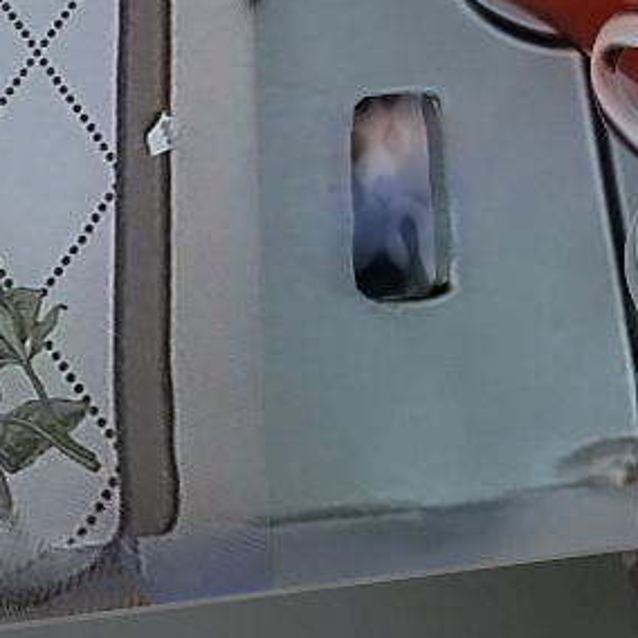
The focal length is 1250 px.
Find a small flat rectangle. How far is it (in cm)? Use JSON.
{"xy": [387, 189], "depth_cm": 47.6}
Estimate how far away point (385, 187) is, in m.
0.476
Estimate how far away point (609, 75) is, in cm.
42.3
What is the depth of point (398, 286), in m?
0.466
